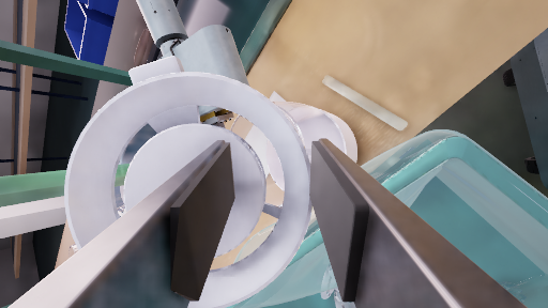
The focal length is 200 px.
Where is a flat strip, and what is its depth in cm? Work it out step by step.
Location: (352, 94)
Edge pixels: (324, 79), (404, 127)
Apparent size = √((404 − 324)² + (127 − 79)²) = 93 px
Physical size ≈ 15.9 cm
Depth = focal length × physical size / apparent size = 200 × 15.9 / 93 = 34.2 cm
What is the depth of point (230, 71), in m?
0.228
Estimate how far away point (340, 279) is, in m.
0.051
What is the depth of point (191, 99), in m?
0.105
